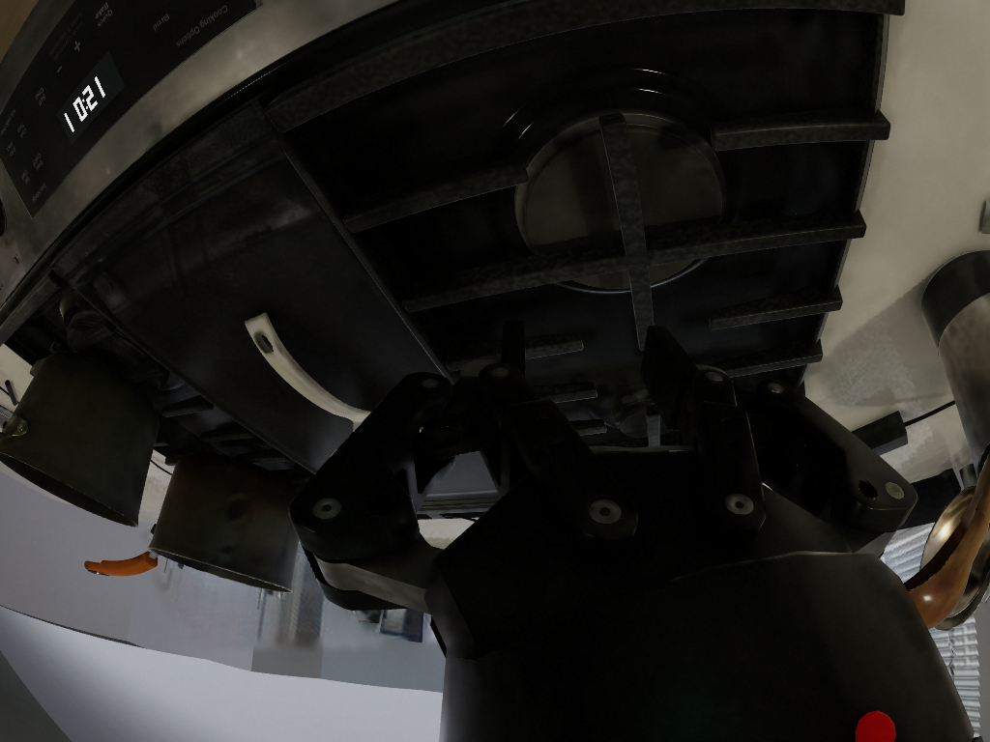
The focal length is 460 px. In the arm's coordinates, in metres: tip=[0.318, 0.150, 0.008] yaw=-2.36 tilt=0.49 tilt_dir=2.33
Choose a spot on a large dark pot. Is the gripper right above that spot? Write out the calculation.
Large dark pot: at (210, 509)
Going straight down, the gripper lands at: (565, 201)
Gap right in the image ≈ -0.333 m
Gap up in the image ≈ -0.283 m
Image right, in the arm's axes = (cos(yaw), sin(yaw)) = (cos(-2.36), sin(-2.36)) = (-0.710, -0.704)
Image up, in the arm's axes = (-sin(yaw), cos(yaw)) = (0.704, -0.710)
Move = gap right · image right + gap up · image up = -0.333 · (-0.710, -0.704) + (-0.283) · (0.704, -0.710) = (0.037, 0.435) m
Goal = tip + move = (0.318, 0.150) + (0.037, 0.435) = (0.355, 0.585) m
Distance to move = √(0.037² + 0.435²) = 0.437 m
Lined up (within 0.02 m)? 0.437 ≥ 0.02, so no
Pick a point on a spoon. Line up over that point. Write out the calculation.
Spoon: at (292, 371)
Going straight down, the gripper lands at: (565, 201)
Gap right in the image ≈ -0.163 m
Gap up in the image ≈ -0.090 m
Image right, in the arm's axes = (cos(yaw), sin(yaw)) = (cos(-2.36), sin(-2.36)) = (-0.710, -0.704)
Image up, in the arm's axes = (-sin(yaw), cos(yaw)) = (0.704, -0.710)
Move = gap right · image right + gap up · image up = -0.163 · (-0.710, -0.704) + (-0.090) · (0.704, -0.710) = (0.052, 0.179) m
Goal = tip + move = (0.318, 0.150) + (0.052, 0.179) = (0.370, 0.329) m
Distance to move = √(0.052² + 0.179²) = 0.186 m
Already lined up (within 0.02 m)? 0.186 ≥ 0.02, so no
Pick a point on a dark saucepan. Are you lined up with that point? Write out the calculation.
Dark saucepan: at (77, 438)
Going straight down, the gripper lands at: (565, 201)
Gap right in the image ≈ -0.372 m
Gap up in the image ≈ -0.112 m
Image right, in the arm's axes = (cos(yaw), sin(yaw)) = (cos(-2.36), sin(-2.36)) = (-0.710, -0.704)
Image up, in the arm's axes = (-sin(yaw), cos(yaw)) = (0.704, -0.710)
Move = gap right · image right + gap up · image up = -0.372 · (-0.710, -0.704) + (-0.112) · (0.704, -0.710) = (0.185, 0.341) m
Goal = tip + move = (0.318, 0.150) + (0.185, 0.341) = (0.503, 0.491) m
Distance to move = √(0.185² + 0.341²) = 0.388 m
Lined up (within 0.02 m)? 0.388 ≥ 0.02, so no
